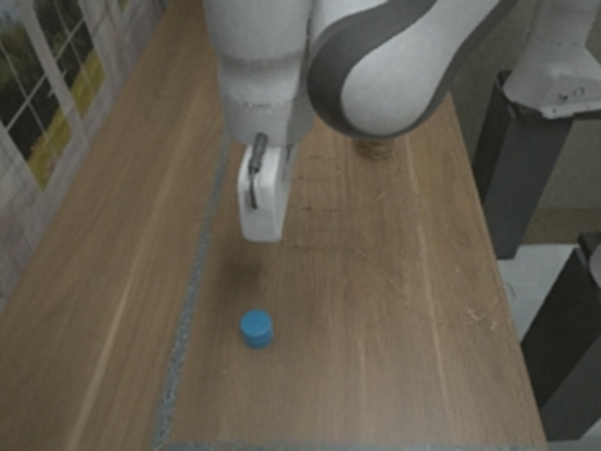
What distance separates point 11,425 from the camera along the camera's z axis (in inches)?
24.52

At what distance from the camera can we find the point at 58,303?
74.1 cm

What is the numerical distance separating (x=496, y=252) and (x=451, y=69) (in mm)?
1120

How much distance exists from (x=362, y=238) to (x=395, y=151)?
237 mm

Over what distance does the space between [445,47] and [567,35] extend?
0.743 m

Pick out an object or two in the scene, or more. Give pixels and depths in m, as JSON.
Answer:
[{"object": "blue cap", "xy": [254, 320], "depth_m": 0.664}]

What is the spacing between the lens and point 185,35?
1.289m

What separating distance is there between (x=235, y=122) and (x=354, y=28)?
17.2 cm

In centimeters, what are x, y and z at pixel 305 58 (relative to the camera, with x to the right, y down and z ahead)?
(0.5, -14.4, 42.6)

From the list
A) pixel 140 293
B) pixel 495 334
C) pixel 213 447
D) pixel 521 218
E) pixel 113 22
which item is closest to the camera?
pixel 213 447

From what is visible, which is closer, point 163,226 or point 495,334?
point 495,334

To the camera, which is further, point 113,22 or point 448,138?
point 113,22

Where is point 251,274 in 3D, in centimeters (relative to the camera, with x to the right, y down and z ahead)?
(-7.4, 7.5, 75.8)

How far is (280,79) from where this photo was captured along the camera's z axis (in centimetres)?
42.0

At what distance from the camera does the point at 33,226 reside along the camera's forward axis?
0.822 m

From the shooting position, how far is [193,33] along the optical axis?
1293mm

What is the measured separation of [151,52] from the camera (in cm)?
123.2

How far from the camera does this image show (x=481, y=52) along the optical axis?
1512mm
